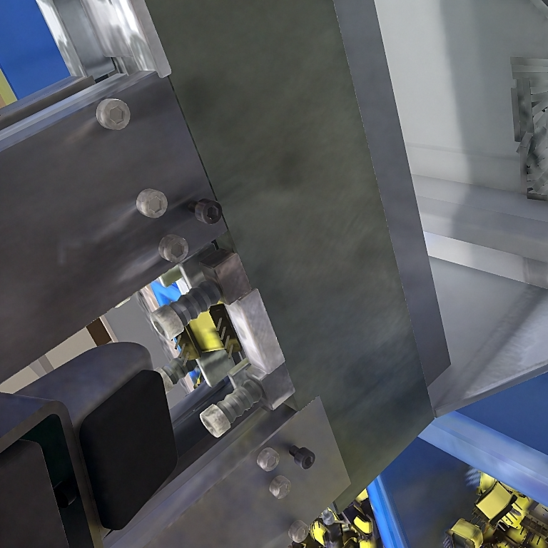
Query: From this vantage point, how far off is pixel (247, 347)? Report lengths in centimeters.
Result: Around 20.3 cm.
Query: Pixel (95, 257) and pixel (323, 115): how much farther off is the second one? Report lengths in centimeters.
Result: Around 3.4 cm.
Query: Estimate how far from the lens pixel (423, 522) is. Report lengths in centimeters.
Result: Around 41.5 cm.
